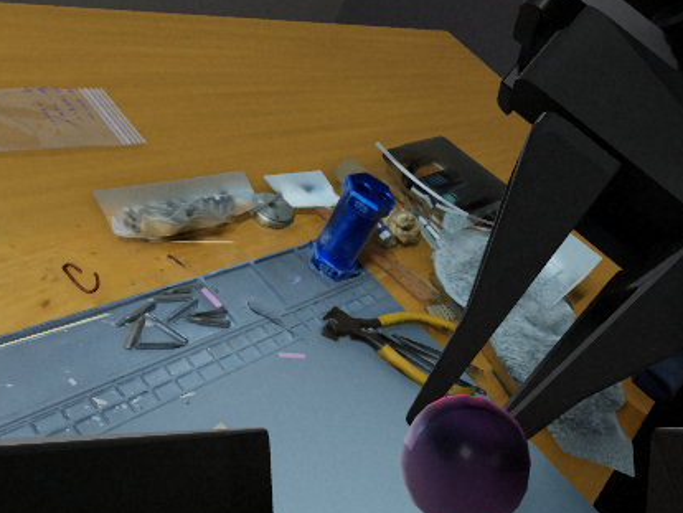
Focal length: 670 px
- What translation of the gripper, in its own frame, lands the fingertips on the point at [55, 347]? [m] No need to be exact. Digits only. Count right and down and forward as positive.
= -0.21, 0.06, 0.27
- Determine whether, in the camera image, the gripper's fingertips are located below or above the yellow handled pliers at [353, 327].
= Below.
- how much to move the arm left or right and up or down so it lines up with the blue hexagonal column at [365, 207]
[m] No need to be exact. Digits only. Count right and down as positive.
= -0.05, -0.01
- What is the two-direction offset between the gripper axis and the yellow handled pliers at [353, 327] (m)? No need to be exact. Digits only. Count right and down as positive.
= -0.06, 0.08
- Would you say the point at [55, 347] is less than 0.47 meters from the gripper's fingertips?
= Yes.
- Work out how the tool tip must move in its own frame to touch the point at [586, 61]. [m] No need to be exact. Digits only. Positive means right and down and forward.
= 0.03, -0.06, 0.07
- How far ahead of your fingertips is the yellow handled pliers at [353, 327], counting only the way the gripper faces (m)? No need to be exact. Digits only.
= 0.39
